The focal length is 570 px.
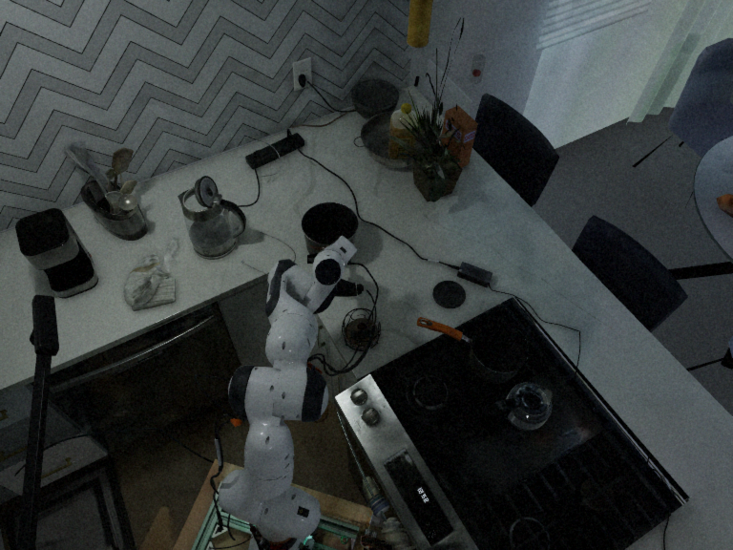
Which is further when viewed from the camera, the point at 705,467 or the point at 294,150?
the point at 294,150

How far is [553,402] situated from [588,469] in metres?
0.21

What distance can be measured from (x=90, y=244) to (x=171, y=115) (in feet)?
1.81

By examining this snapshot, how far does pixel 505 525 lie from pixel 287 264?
0.93 metres

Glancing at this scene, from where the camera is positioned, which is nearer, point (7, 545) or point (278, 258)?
point (278, 258)

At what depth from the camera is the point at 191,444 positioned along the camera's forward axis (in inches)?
100.92

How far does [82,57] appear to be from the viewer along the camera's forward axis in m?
1.77

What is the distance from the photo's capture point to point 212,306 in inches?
79.17

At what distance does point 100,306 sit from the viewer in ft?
6.25

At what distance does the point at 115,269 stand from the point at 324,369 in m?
0.98

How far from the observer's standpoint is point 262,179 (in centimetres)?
224.4

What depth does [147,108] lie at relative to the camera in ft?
6.58

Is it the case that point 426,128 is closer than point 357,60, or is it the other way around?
point 426,128

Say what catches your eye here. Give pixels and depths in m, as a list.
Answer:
- dark bowl (367, 93): 2.429 m
- coffee machine (48, 239): 1.743 m
- gas stovetop (382, 370): 1.771 m
- glass electric kettle (205, 236): 1.913 m
- saucepan (490, 341): 1.809 m
- potted plant (430, 182): 2.076 m

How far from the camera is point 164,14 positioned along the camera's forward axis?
5.892ft

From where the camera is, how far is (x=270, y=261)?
2.02 m

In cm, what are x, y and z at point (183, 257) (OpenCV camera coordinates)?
(-65.0, -6.3, 202.4)

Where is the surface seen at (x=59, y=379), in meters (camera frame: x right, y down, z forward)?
(-1.000, 0.341, 1.855)
